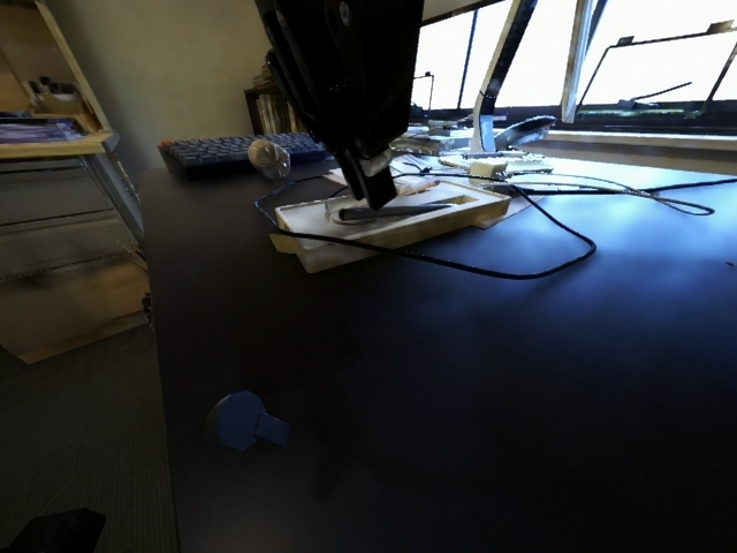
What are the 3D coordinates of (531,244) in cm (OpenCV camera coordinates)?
(13.2, -2.6, 18.8)

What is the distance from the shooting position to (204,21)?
1271 mm

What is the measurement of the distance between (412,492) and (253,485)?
0.146ft

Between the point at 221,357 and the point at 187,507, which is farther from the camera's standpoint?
the point at 221,357

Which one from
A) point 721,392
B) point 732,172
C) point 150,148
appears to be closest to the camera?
point 721,392

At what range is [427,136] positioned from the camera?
1.934 ft

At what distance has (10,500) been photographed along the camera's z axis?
597 millimetres

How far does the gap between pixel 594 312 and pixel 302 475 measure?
0.155m

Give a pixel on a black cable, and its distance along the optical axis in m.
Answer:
(417,256), 0.134 m

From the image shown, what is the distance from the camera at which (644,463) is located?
0.070 metres

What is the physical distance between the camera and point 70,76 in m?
1.069

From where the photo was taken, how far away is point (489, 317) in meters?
0.120

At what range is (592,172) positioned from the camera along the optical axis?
17.05 inches

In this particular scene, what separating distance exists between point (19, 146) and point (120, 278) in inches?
18.88

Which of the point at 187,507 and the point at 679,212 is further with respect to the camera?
the point at 679,212

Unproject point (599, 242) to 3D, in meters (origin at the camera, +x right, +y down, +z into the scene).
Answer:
(0.191, -0.028, 0.192)

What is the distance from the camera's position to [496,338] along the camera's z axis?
0.109 m

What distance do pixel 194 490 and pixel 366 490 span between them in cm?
4.8
